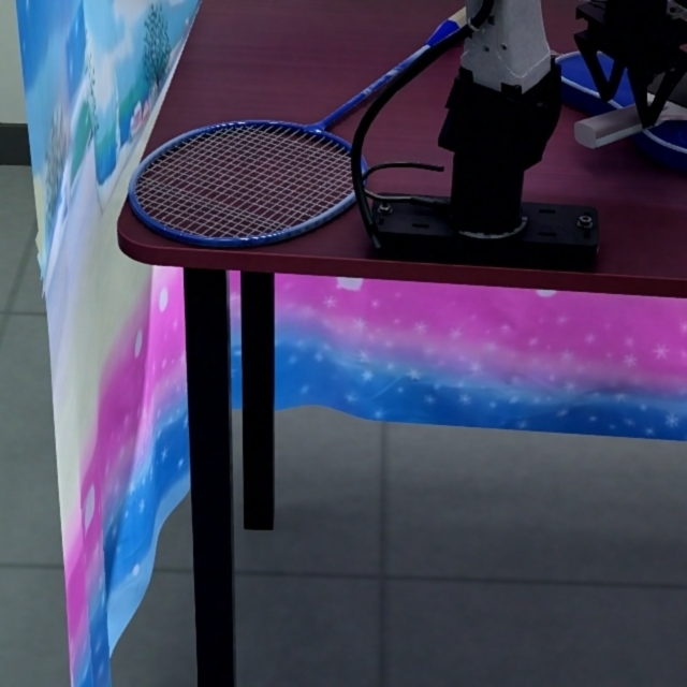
**What distance separates the badminton racket at pixel <316, 128> from the camera? Reply in plain English.**
From the viewpoint of this photo, the badminton racket at pixel <316, 128> is 1.73m away.

**Tell me whether the spot at pixel <290, 183> is closer to the camera than the spot at pixel <228, 682>.**
Yes.

**So how far away from us is the spot at pixel <346, 410> in this picture? Reply in plain English.**
The spot at pixel <346, 410> sits 2.41m from the camera.

